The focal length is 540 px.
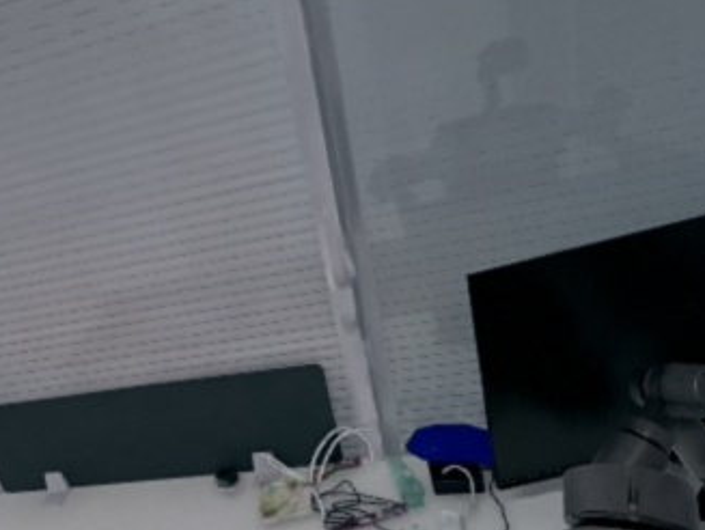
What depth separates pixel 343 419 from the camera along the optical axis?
1.107 m

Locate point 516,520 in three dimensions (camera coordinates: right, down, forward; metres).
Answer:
(0.254, 0.430, 0.958)

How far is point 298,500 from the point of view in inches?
39.15

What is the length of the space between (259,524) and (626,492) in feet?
2.563

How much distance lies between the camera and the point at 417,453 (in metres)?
1.037

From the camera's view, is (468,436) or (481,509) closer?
(481,509)

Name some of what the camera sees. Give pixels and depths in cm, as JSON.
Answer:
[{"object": "black box", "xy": [453, 475], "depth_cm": 101.8}, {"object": "mottled rectangular box", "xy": [281, 496], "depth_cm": 100.8}]

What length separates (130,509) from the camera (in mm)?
1044

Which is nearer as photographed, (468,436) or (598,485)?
(598,485)

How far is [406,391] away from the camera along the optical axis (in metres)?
1.092

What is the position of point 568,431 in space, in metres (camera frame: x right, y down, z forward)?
(0.305, 0.257, 0.891)

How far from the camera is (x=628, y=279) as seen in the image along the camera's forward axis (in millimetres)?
845

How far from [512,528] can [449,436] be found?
0.579 ft

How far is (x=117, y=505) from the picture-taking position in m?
1.058

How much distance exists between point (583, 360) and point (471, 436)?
281 mm

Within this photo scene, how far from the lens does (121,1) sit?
81.3cm

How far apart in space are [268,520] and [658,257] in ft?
2.483
